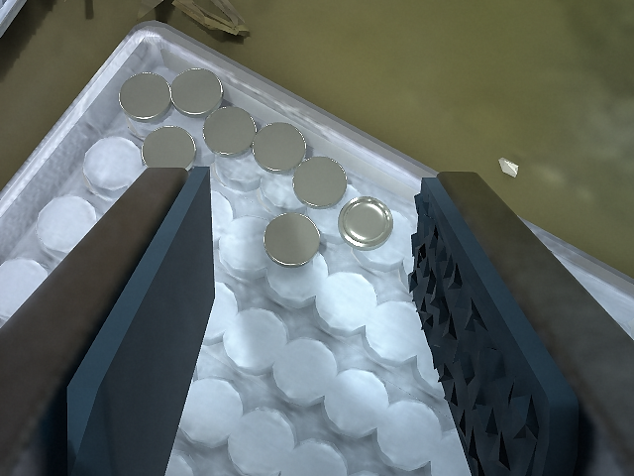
gripper move toward the silver button battery at [296, 244] (meters; count right and down and forward as positive)	[0.00, 0.02, 0.04]
the surface at [189, 413] side relative to gripper (left/right)	left
side shift to align with the white tray at [363, 166] (meters; count right as positive)	0.01
wrist-cam end effector alignment to the surface at [437, 59] (meters; use signs: + is right and down)	[0.03, -0.02]
